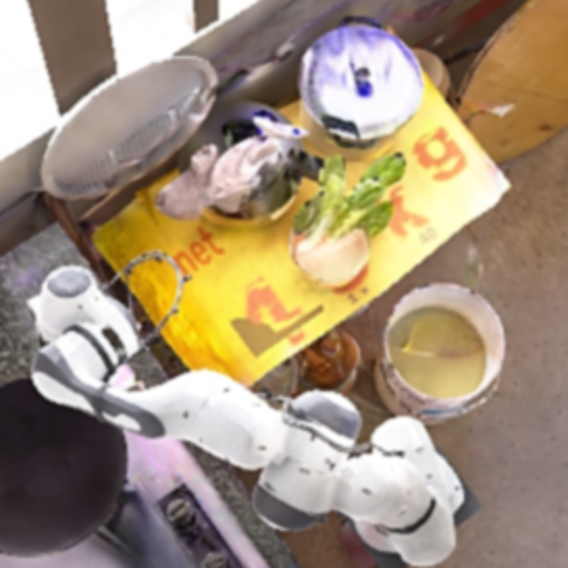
Tell me the distance from the viewpoint to the round wooden furniture at (523, 105). I need it in meters.
3.4

How far away from the viewer does pixel (350, 71) sit, in meters?
2.9

I'd like the distance from the camera to the white bucket at (419, 381). I need it in meters.
3.3

Say whether the black pan at (7, 481) is located less than 1 meter from the camera that shot this.
No

From this vantage point, how far off is pixel (446, 15), in meters?
3.5

nearer the camera? pixel (512, 157) or pixel (460, 130)
pixel (460, 130)

Could you figure out which of pixel (348, 175) and pixel (48, 53) is farther away?
pixel (348, 175)

